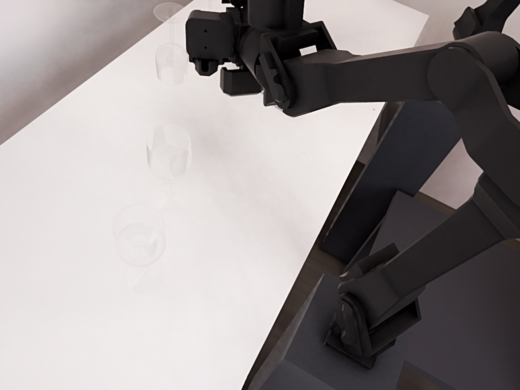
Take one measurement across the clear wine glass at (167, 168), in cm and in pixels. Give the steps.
True size ≈ 5.2 cm
Edges: (148, 168), (189, 168)
Apparent size = 189 - 148 = 41 px
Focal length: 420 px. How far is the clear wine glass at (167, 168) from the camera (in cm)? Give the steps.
Depth = focal length · true size / apparent size = 420 · 5.2 / 41 = 53.3 cm
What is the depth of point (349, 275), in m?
0.448
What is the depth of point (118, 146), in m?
0.672
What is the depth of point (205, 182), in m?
0.660
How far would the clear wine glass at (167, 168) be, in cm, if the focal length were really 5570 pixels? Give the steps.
Depth = focal length · true size / apparent size = 5570 · 5.2 / 41 = 706.4 cm
